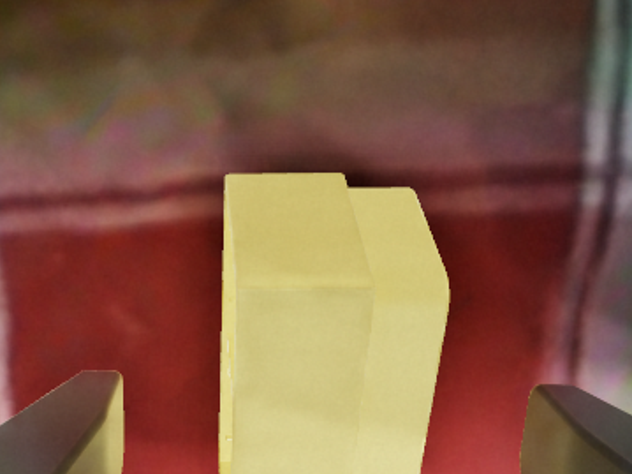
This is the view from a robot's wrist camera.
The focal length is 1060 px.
If I'm looking through this camera, how far away is the spot at <430, 279>? -> 104 millimeters
If I'm looking through this camera, how far away is the yellow block at <349, 337>? -> 103 millimeters
If I'm looking through this camera, how far away is the spot at <405, 249>? -> 107 millimeters
If I'm looking through this camera, how far away is the spot at <375, 335>? -> 104 millimeters
If I'm looking through this camera, how far away is the spot at <271, 279>? -> 100 millimeters
If I'm looking through this camera, how far away is the spot at <361, 309>? -> 102 millimeters
